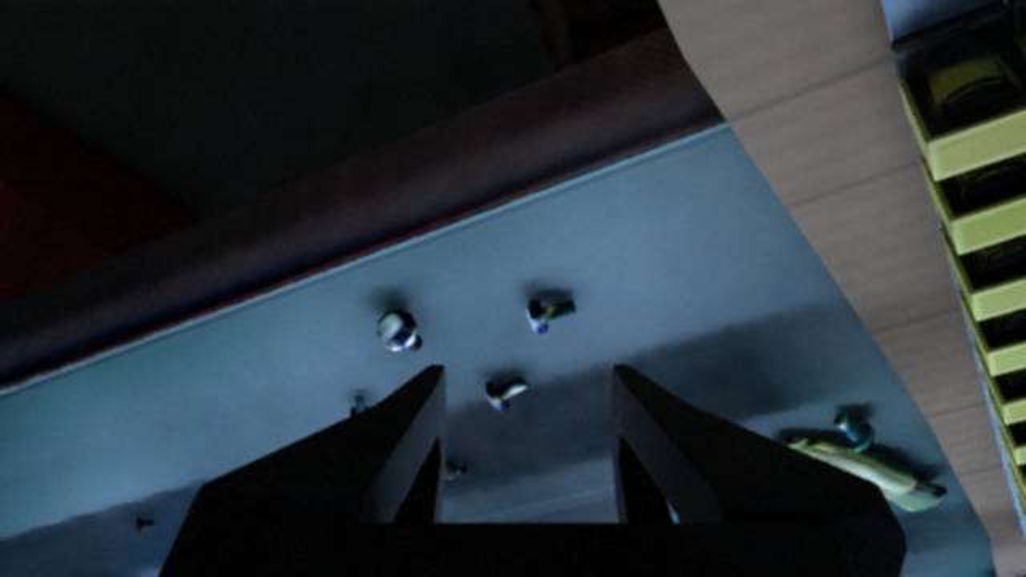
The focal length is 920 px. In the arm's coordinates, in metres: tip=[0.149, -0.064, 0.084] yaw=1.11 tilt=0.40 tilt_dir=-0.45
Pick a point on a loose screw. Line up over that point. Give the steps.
Loose screw: pixel (537, 313)
Where the gripper would land: (525, 213)
Gap right in the image ≈ 0.003 m
Gap up in the image ≈ -0.029 m
Image right, in the arm's axes = (cos(yaw), sin(yaw)) = (cos(1.11), sin(1.11)) = (0.445, 0.896)
Image up, in the arm's axes = (-sin(yaw), cos(yaw)) = (-0.896, 0.445)
Move = gap right · image right + gap up · image up = 0.003 · (0.445, 0.896) + (-0.029) · (-0.896, 0.445) = (0.027, -0.010) m
New position = tip + move = (0.149, -0.064) + (0.027, -0.010) = (0.176, -0.074) m
Length of the move = √(0.027² + (-0.010)²) = 0.029 m
Lined up to begin with (within 0.02 m)? 0.029 ≥ 0.02, so no
